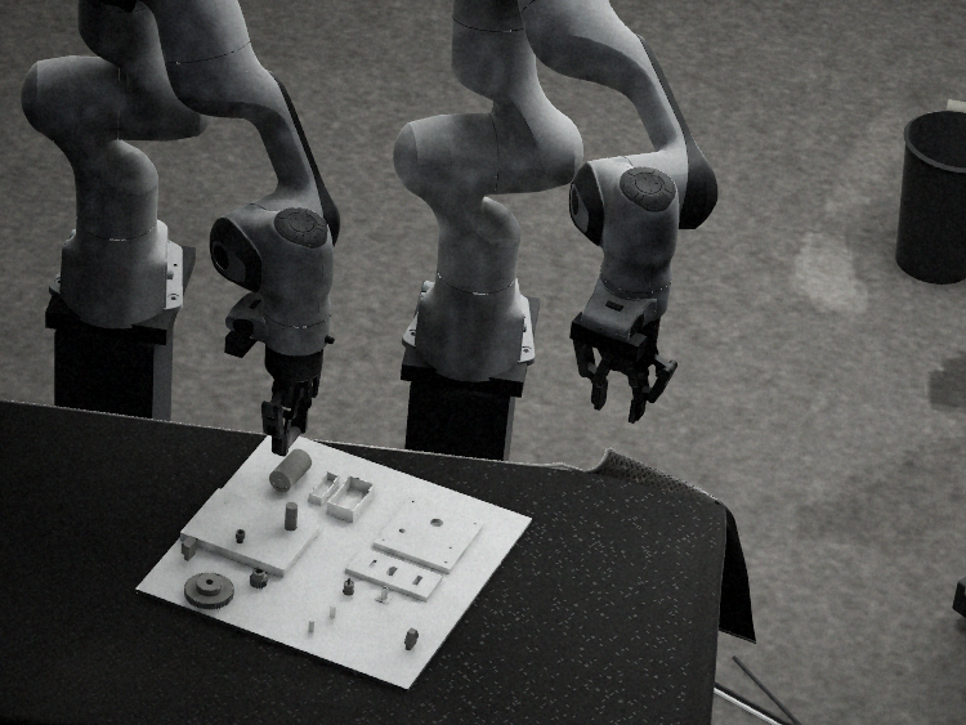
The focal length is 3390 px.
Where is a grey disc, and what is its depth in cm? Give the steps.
Pixel: (206, 591)
Endpoints: (184, 591), (234, 591)
Apparent size = 234 - 184 = 50 px
True size ≈ 6.3 cm
Depth = focal length · true size / apparent size = 3390 · 6.3 / 50 = 427.1 cm
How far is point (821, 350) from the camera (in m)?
6.234
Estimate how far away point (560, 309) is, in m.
6.241
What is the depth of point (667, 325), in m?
6.241
